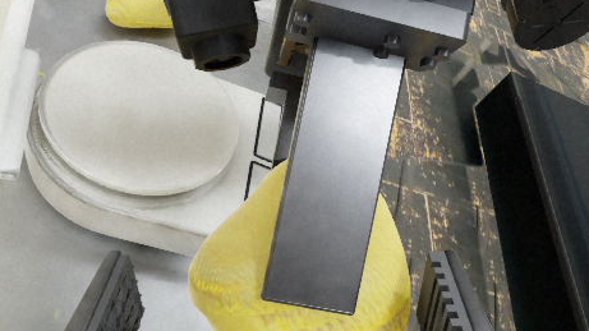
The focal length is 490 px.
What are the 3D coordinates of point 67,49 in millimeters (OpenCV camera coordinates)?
(-195, -99, 426)

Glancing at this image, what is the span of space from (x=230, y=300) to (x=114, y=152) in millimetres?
225

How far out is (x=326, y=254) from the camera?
11.9 centimetres

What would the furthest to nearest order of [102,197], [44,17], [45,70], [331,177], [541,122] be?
1. [541,122]
2. [44,17]
3. [45,70]
4. [102,197]
5. [331,177]

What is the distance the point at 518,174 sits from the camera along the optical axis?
5.482 feet

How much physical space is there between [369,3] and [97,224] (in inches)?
11.00

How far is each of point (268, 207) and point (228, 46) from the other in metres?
0.05

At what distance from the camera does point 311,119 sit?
11.9cm

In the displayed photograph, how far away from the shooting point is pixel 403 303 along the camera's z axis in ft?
0.43

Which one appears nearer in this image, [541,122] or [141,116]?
[141,116]

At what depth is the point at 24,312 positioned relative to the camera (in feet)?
0.97

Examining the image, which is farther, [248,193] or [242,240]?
[248,193]

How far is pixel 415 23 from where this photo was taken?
0.338 ft

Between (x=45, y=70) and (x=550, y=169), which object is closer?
(x=45, y=70)

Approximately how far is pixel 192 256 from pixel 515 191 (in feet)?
5.05

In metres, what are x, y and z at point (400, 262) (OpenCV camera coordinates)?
(0.029, 0.027, 0.133)

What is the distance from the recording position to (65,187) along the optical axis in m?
0.31

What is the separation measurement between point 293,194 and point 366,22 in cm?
4.3

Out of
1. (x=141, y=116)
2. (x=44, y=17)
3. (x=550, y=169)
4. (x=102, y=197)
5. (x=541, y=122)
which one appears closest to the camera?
(x=102, y=197)

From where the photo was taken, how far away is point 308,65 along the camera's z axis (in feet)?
0.39

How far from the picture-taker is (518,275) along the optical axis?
1.51 m

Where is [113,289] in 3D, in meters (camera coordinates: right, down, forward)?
(-0.043, 0.030, 0.116)

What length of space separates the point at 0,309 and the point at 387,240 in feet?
0.87
